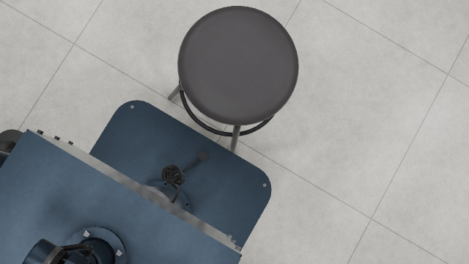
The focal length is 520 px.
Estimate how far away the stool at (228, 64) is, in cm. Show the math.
Physical span ≈ 32.0 cm
Edges: (187, 30), (281, 108)
Apparent span = √((281 - 187)² + (108 - 30)²) = 122 px
Distance = focal length × physical span / apparent span = 520 × 32.0 / 122 = 136.4 cm
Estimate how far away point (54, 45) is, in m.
1.785
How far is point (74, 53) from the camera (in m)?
1.787
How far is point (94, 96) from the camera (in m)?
1.777
